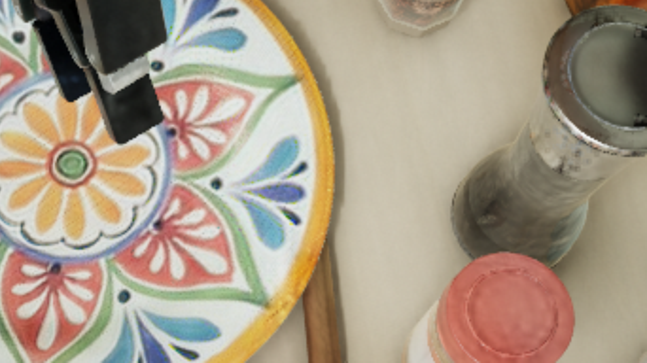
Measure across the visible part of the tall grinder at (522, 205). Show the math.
Physical size ≈ 6.1 cm
Edges: (473, 166), (573, 245)
Size in the image = √((573 - 473)² + (245 - 166)²) = 127 px
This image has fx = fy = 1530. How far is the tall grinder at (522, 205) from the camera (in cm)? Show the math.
Distance from the camera = focal length · physical size / size in the image = 1530 · 6.1 / 127 = 73.5 cm
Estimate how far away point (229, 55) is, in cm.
80.2
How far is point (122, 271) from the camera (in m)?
0.765
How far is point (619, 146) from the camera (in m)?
0.599
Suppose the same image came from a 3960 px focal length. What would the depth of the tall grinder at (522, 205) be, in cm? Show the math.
Distance from the camera = focal length · physical size / size in the image = 3960 · 6.1 / 127 = 190.2 cm
